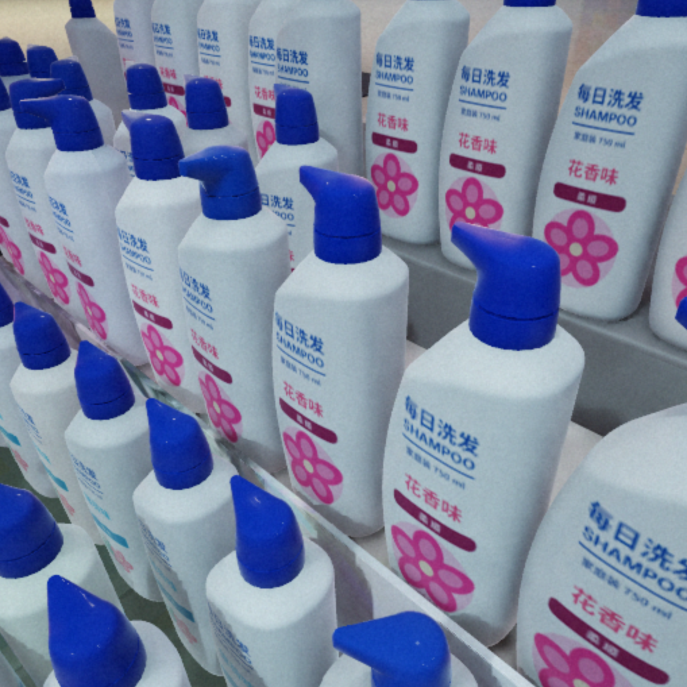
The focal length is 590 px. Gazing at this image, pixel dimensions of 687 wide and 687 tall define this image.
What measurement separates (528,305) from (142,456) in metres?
0.324

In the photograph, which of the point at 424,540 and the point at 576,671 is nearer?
the point at 576,671

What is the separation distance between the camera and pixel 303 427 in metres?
0.378

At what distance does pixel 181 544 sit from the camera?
37.6 cm

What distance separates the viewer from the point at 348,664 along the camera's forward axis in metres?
0.292

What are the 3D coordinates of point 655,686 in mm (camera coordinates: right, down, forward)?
(130, 143, 235)

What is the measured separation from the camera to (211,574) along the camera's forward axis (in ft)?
1.143

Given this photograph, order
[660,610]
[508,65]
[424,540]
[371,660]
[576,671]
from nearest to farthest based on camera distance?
[660,610]
[371,660]
[576,671]
[424,540]
[508,65]

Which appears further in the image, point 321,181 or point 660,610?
point 321,181

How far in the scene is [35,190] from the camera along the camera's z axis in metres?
0.575

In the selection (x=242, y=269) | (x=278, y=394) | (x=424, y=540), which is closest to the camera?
(x=424, y=540)

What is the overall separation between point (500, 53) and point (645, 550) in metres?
0.360

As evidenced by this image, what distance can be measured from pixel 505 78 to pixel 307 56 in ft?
0.609

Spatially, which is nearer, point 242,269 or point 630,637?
point 630,637

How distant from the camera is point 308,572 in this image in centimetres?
31.7

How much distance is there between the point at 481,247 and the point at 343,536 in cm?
21.6

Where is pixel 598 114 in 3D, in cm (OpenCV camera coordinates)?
(16.8, -15.1, 38.9)

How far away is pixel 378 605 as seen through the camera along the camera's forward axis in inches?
14.42

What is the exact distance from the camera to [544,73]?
0.428 meters

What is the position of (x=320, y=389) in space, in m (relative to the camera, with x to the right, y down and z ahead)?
(-0.013, 0.027, 0.345)

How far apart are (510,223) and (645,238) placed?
0.358 feet

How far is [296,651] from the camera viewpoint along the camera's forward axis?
32.0 cm

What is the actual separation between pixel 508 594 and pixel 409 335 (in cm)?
33.3
